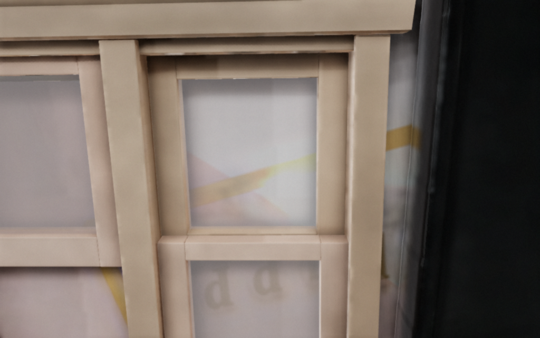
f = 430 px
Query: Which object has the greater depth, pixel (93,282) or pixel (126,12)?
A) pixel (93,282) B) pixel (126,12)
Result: A) pixel (93,282)
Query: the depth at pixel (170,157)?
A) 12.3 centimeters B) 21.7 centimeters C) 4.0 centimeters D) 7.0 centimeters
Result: A) 12.3 centimeters
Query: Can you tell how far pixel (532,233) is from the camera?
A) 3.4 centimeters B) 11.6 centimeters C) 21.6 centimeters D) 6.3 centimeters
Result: B) 11.6 centimeters
